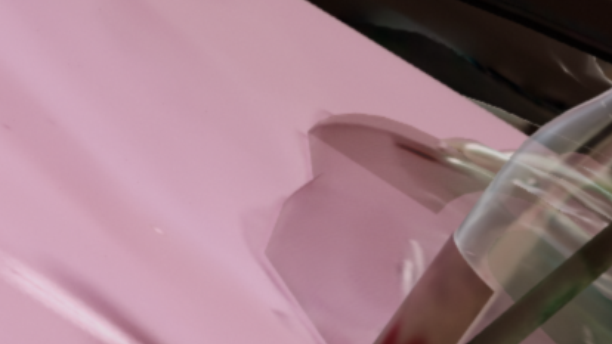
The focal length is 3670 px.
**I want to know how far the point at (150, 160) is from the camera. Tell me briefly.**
0.734 meters, roughly.

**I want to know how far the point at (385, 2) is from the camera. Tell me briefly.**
1.219 meters, roughly.

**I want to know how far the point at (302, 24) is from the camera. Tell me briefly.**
0.931 meters, roughly.

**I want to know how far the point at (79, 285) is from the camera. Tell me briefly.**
0.637 meters, roughly.

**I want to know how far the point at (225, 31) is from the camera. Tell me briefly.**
0.872 meters, roughly.

